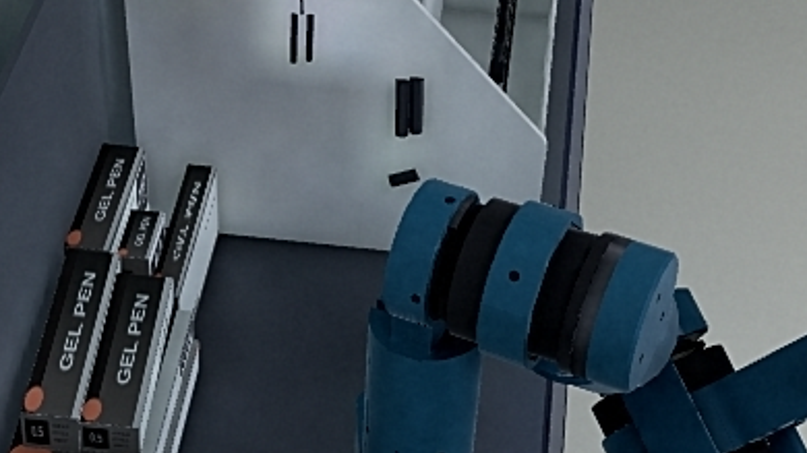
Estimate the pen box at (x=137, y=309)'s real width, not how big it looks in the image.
roughly 1.6 inches
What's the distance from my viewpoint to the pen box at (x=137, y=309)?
roughly 44.0 inches
